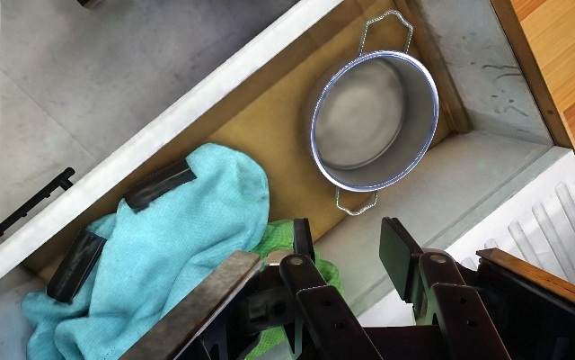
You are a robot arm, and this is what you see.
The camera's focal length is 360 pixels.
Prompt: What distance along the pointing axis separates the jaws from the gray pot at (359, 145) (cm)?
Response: 12.0 cm

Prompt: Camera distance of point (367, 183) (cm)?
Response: 26.6 cm

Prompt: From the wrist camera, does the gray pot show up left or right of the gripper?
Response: right

